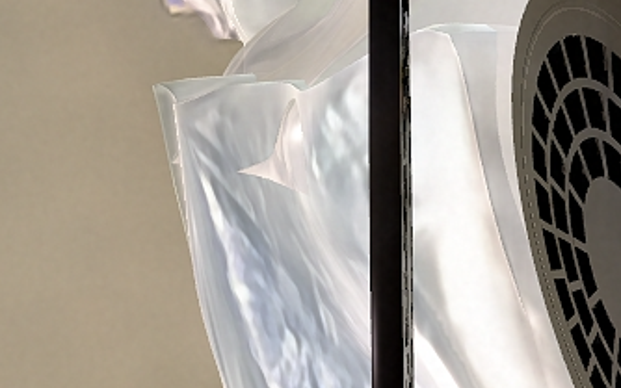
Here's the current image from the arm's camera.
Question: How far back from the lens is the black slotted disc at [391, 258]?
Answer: approx. 0.104 metres

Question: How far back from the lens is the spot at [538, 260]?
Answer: approx. 0.274 metres

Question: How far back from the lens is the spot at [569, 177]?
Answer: approx. 0.243 metres

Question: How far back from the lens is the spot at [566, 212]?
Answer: approx. 0.257 metres

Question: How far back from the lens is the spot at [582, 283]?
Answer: approx. 0.250 metres

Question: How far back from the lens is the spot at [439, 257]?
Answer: approx. 0.379 metres

